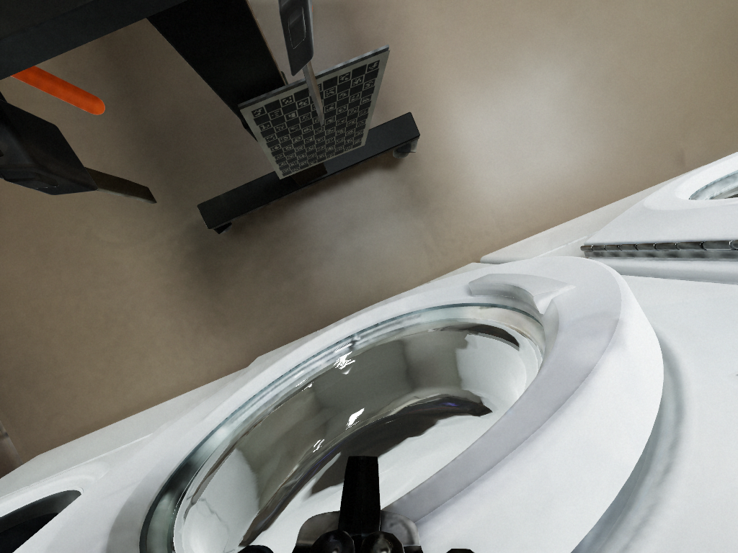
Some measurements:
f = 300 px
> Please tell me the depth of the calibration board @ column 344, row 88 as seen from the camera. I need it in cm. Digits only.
40.5
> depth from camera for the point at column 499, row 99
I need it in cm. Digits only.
88.3
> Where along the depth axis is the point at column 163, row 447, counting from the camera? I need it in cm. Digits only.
34.2
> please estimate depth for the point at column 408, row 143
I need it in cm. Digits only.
81.7
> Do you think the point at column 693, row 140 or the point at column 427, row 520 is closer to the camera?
point at column 427, row 520
